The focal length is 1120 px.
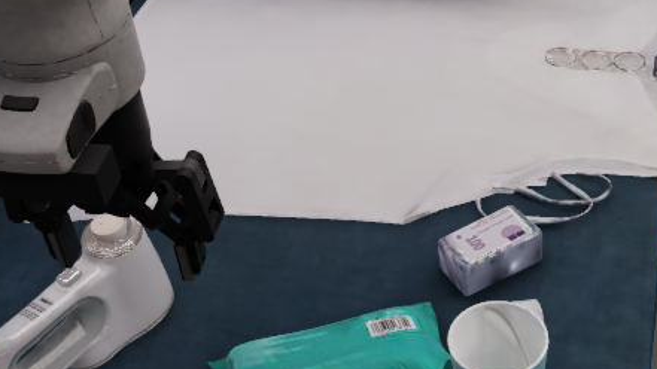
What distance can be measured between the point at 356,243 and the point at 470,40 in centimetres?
34.7

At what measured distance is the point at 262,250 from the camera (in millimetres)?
1106

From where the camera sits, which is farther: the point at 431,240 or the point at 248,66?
the point at 248,66

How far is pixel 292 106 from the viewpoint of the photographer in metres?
1.27

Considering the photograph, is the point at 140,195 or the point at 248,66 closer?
the point at 140,195

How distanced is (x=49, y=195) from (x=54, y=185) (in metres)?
0.01

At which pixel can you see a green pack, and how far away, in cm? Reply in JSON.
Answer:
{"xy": [374, 351], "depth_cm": 94.5}

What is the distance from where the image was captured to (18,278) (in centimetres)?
112.0

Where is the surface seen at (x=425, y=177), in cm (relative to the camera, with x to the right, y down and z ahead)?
(10.0, -0.7, 115.2)

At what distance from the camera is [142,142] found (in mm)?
699

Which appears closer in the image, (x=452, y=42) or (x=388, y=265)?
(x=388, y=265)

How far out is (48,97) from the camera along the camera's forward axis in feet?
2.04

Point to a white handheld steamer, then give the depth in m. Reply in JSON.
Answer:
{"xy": [124, 262], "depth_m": 0.997}

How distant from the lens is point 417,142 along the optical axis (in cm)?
119.5

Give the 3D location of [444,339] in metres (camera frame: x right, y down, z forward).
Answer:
(0.104, 0.139, 0.993)

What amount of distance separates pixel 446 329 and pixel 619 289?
163 mm

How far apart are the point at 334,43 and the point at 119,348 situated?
1.620 ft

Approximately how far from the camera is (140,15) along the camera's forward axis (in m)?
1.45

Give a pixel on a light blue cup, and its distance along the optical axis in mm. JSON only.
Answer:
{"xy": [511, 332], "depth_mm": 900}

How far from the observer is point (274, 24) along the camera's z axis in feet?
4.58
